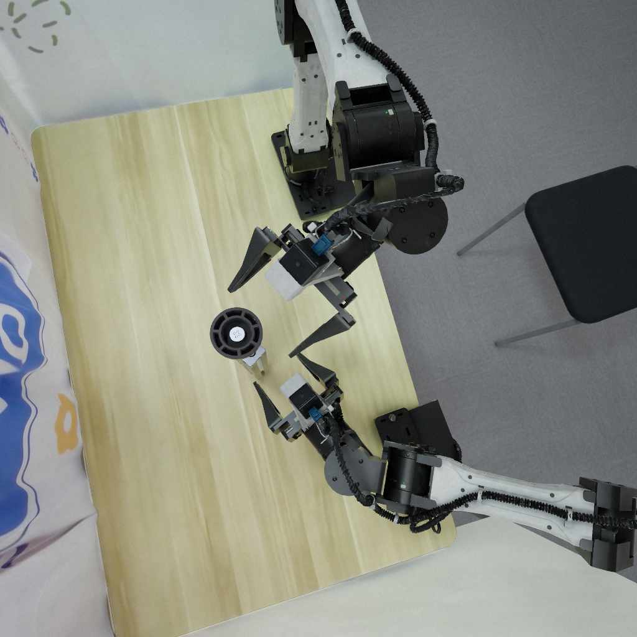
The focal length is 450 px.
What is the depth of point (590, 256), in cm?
129.1
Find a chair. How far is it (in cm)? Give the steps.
Position in the image: (592, 271)
Edges: (540, 190), (582, 323)
Size in the image = sqrt((582 - 540)**2 + (323 - 190)**2) = 139 px
Actual size ~ 40.6 cm
Depth = focal length * actual size / size in the image = 450 * 40.6 / 139 = 131.4 cm
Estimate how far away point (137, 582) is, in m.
0.775
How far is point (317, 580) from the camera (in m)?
0.804
